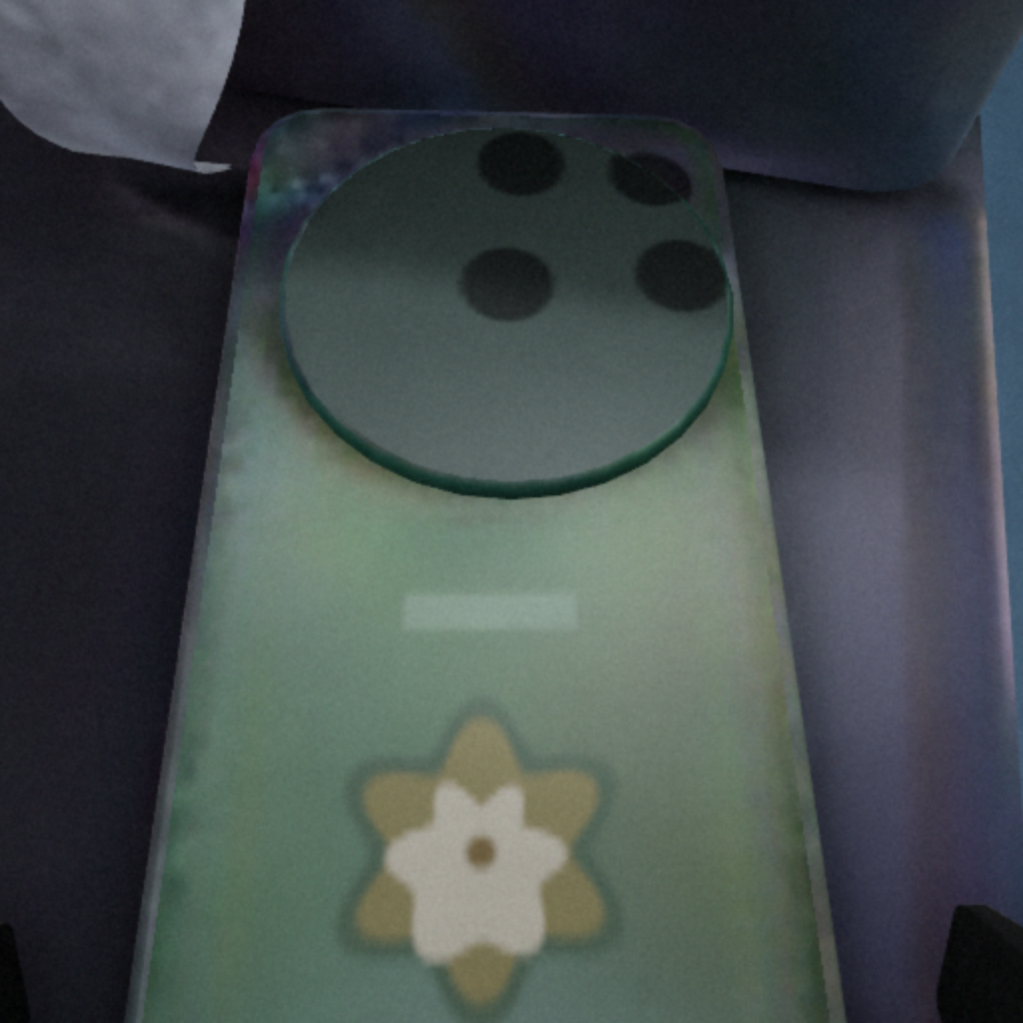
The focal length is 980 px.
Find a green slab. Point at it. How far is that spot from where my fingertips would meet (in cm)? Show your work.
Where the fingertips would meet: at (494, 959), depth ≈ 10.3 cm
Green slab: at (452, 802), depth ≈ 11.0 cm
Forward = object depth − fingertip depth = 11.0 − 10.3 = 0.7 cm
Right of the fingertips ≈ -0.5 cm
Down from the fingertips ≈ -1.5 cm
Straight-line distance = √(forward² + right² + down²) = √(0.7² + (-0.5)² + (-1.5)²) = 1.7 cm
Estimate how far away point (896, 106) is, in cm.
15.5
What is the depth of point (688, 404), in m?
0.132
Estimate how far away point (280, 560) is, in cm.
12.2
